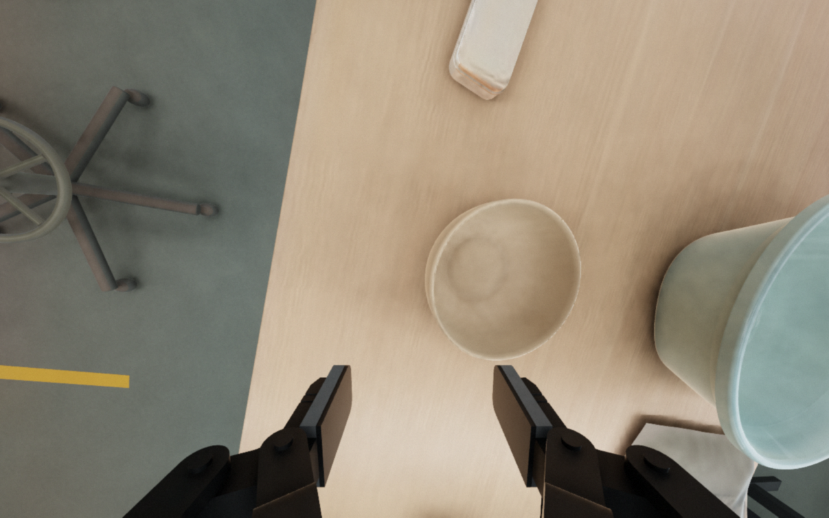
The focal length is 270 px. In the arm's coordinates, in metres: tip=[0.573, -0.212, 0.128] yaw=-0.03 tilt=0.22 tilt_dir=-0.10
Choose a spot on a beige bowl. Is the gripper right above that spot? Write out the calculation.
Beige bowl: at (490, 300)
Where the gripper would land: (394, 312)
Error right in the picture ~ 0.074 m
Error up in the picture ~ 0.008 m
Picture right, in the arm's axes = (cos(yaw), sin(yaw)) = (cos(-0.03), sin(-0.03)) = (1.000, -0.030)
Picture up, in the arm's axes = (-sin(yaw), cos(yaw)) = (0.030, 1.000)
Move = error right * picture right + error up * picture up = 0.074 * (1.000, -0.030) + 0.008 * (0.030, 1.000) = (0.074, 0.006) m
Goal = tip + move = (0.573, -0.212) + (0.074, 0.006) = (0.647, -0.206) m
Length of the move = sqrt(0.074**2 + 0.006**2) = 0.074 m
Lined up (within 0.02 m)? 0.074 >= 0.02, so no
